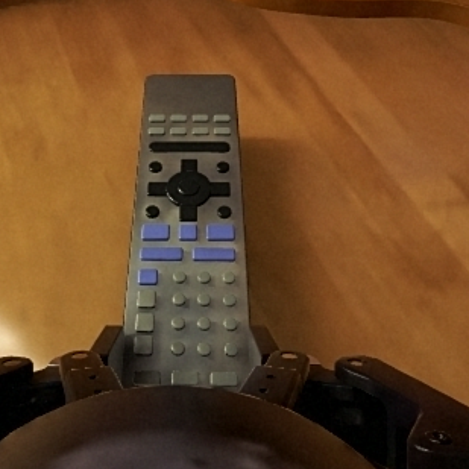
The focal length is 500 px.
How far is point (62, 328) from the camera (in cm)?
24.5
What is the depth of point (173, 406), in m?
0.06
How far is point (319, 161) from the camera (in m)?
0.30
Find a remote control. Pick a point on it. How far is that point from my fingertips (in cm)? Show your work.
Where the fingertips would meet: at (186, 349), depth ≈ 19.6 cm
Remote control: at (204, 289), depth ≈ 20.5 cm
Ahead = object depth − fingertip depth = 20.5 − 19.6 = 0.9 cm
Right of the fingertips ≈ 0.7 cm
Down from the fingertips ≈ -2.2 cm
Straight-line distance = √(ahead² + right² + down²) = √(0.9² + 0.7² + (-2.2)²) = 2.5 cm
